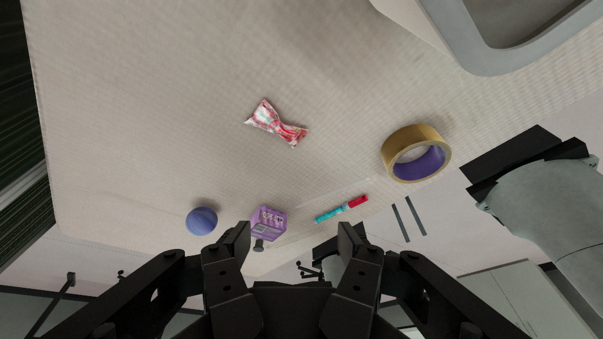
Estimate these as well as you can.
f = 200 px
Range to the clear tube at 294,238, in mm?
547 millimetres

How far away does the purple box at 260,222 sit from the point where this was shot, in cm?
42.7 centimetres

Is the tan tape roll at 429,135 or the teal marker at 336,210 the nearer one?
the tan tape roll

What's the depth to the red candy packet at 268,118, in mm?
294 millimetres

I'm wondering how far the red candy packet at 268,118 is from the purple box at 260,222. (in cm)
23.4 centimetres

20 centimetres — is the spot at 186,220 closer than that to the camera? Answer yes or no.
no

